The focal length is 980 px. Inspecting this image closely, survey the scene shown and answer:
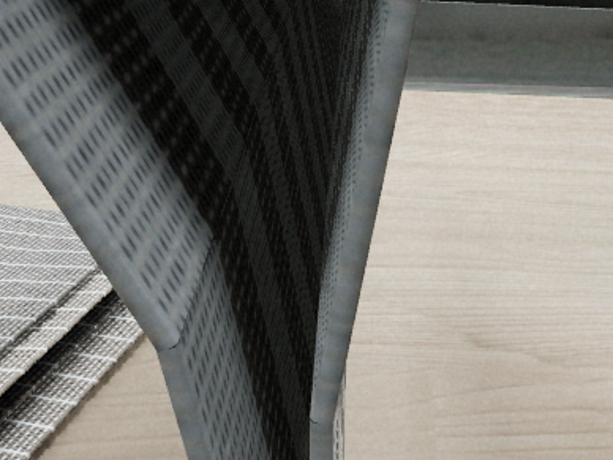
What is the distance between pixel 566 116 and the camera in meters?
0.576

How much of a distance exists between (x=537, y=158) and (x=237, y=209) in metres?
0.434

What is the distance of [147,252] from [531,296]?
0.305 metres

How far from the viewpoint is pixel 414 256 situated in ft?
1.258

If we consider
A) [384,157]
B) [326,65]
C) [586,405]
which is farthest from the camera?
[586,405]

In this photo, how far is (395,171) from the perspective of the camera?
477 millimetres

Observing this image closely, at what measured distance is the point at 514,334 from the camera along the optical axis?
32.6 centimetres

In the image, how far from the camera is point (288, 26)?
0.152m

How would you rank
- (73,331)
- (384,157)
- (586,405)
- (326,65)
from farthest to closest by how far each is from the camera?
(73,331)
(586,405)
(326,65)
(384,157)

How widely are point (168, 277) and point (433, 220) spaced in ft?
1.186

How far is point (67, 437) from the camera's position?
0.882ft

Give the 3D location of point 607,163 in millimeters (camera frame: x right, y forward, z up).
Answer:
(155, 496, 34)

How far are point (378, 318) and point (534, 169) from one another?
184 millimetres

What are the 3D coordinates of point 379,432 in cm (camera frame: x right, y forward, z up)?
(2.1, 27.2, -5.7)

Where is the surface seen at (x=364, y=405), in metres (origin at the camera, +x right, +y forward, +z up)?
(0.017, 0.284, -0.051)

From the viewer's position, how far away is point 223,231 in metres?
0.079

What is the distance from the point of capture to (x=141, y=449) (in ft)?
0.865

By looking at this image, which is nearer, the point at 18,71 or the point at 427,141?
the point at 18,71

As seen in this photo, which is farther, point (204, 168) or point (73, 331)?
point (73, 331)

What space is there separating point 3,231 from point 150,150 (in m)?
0.312

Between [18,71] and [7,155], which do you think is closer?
[18,71]

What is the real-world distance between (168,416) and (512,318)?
0.417 feet

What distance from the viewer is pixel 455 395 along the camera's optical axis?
29.0 cm
